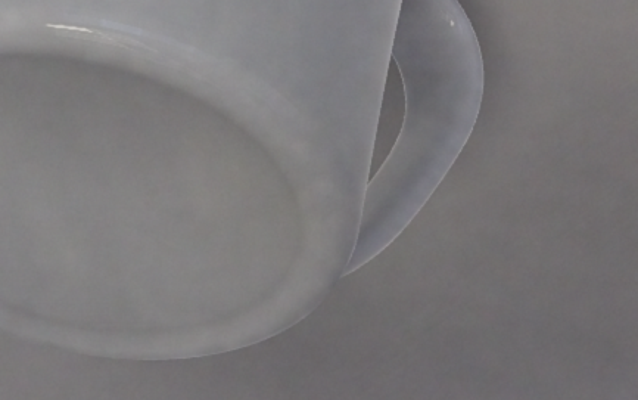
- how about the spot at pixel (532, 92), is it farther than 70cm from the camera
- No
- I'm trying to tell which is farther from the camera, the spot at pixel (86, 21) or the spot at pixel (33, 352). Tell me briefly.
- The spot at pixel (33, 352) is further.
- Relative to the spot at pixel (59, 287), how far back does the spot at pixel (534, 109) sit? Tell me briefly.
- The gap is 10.8cm.
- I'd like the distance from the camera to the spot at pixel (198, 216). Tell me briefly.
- The spot at pixel (198, 216) sits about 17.7cm away.
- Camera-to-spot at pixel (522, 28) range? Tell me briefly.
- I'd estimate 28.3cm.
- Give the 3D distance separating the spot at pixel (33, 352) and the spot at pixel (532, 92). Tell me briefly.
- My estimate is 16.8cm.
